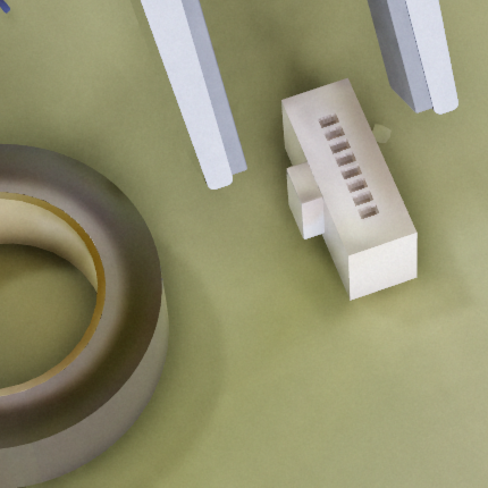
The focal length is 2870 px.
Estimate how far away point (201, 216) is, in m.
0.52
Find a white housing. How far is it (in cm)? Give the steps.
Pixel: (336, 202)
Opposite edges: (297, 94), (383, 288)
Size in the image = √((383 − 297)² + (288 − 94)²) = 212 px
Physical size ≈ 3.7 cm
Distance from the camera = focal length × physical size ÷ size in the image = 2870 × 3.7 ÷ 212 = 50.1 cm
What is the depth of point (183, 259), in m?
0.51
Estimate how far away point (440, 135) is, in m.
0.52
